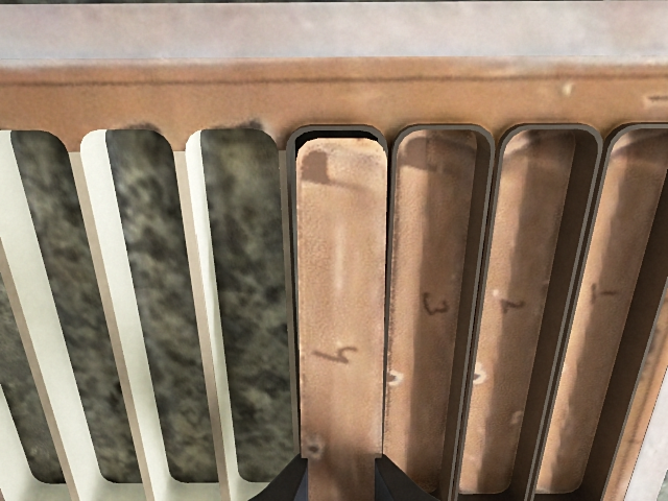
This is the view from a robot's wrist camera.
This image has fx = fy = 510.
Query: Give me the range from the camera to the brown wooden slat at (331, 317). Give it in m. Answer in a sentence.
Result: The brown wooden slat at (331, 317) sits about 0.122 m away.
Query: Camera distance of pixel (382, 496) (m)? Answer in a sentence.
Result: It's about 0.114 m away.
Query: Guess how far pixel (654, 295) is from the lens. Give it in m. Answer in a sentence.
Result: It's about 0.132 m away.
Query: Pixel (545, 127) — depth (m)? Tell me briefly.
Result: Somewhere near 0.112 m.
Query: Say how far pixel (654, 295) is from the brown wooden slat at (331, 317). Give it in m. Tell me briefly.
Result: About 0.085 m.
Query: Can you tell me which is farther away, pixel (572, 500) or pixel (208, 22)? Answer in a sentence.
Result: That would be pixel (572, 500).
Query: Camera-to-pixel (26, 338) range (m)? Tell me briefly.
Result: 0.137 m.
Query: Camera-to-pixel (547, 24) range (m)? Answer in a sentence.
Result: I'd say 0.105 m.
